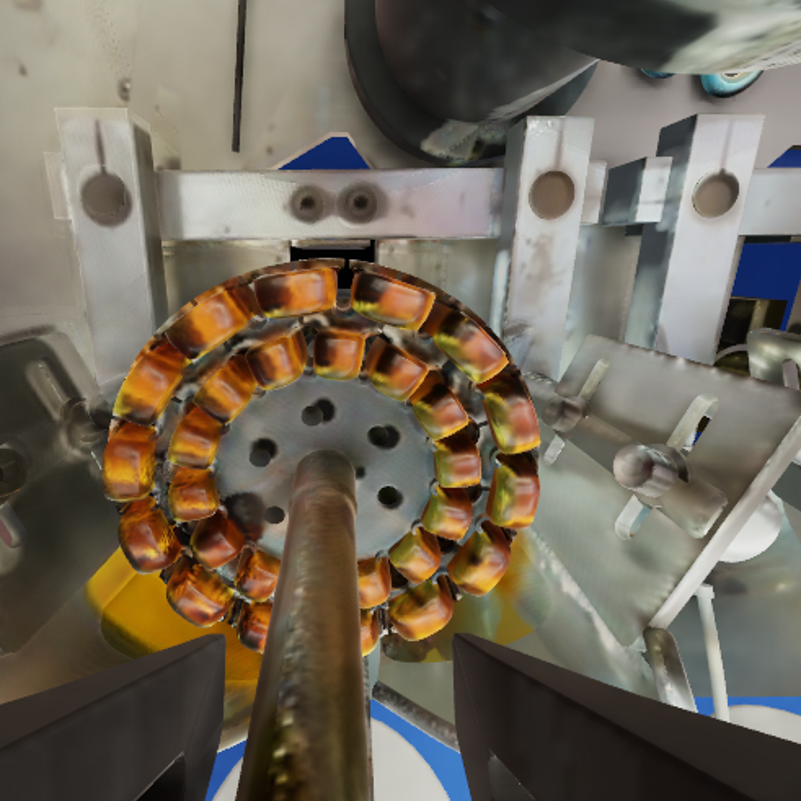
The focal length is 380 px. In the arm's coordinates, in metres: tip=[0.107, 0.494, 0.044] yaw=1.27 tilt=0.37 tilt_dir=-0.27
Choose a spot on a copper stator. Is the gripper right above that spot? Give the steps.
Copper stator: pixel (330, 472)
Spot straight below the gripper: (339, 472)
Gap right in the picture: about -0.002 m
Gap up in the picture: about 0.008 m
Picture right, in the arm's axes = (cos(yaw), sin(yaw)) = (cos(1.27), sin(1.27)) = (0.296, 0.955)
Picture up, in the arm's axes = (-sin(yaw), cos(yaw)) = (-0.955, 0.296)
Move = gap right * picture right + gap up * picture up = -0.002 * (0.296, 0.955) + 0.008 * (-0.955, 0.296) = (-0.008, 0.000) m
Goal = tip + move = (0.107, 0.494) + (-0.008, 0.000) = (0.099, 0.494) m
Distance to move = sqrt((-0.008)^2 + 0.000^2) = 0.008 m
Lined up (within 0.02 m)? 0.008 < 0.02, so yes
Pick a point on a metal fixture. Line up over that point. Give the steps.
Metal fixture: pixel (681, 305)
Spot straight below the gripper: (339, 472)
Gap right in the picture: about 0.163 m
Gap up in the picture: about 0.041 m
Picture right, in the arm's axes = (cos(yaw), sin(yaw)) = (cos(1.27), sin(1.27)) = (0.296, 0.955)
Picture up, in the arm's axes = (-sin(yaw), cos(yaw)) = (-0.955, 0.296)
Move = gap right * picture right + gap up * picture up = 0.163 * (0.296, 0.955) + 0.041 * (-0.955, 0.296) = (0.009, 0.168) m
Goal = tip + move = (0.107, 0.494) + (0.009, 0.168) = (0.116, 0.662) m
Distance to move = sqrt(0.009^2 + 0.168^2) = 0.168 m
Lined up before the move (within 0.02 m)? 0.168 >= 0.02, so no
